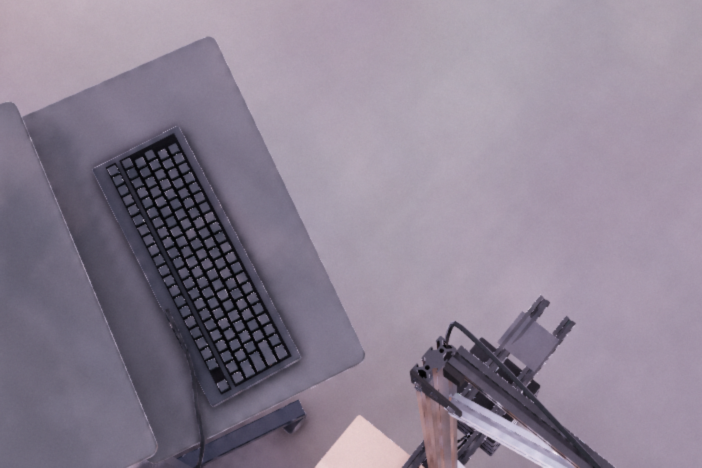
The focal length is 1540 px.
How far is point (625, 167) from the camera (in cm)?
349.6
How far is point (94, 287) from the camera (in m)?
2.453
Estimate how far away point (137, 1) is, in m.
3.594
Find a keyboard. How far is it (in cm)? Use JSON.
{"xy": [215, 324], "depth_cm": 241.6}
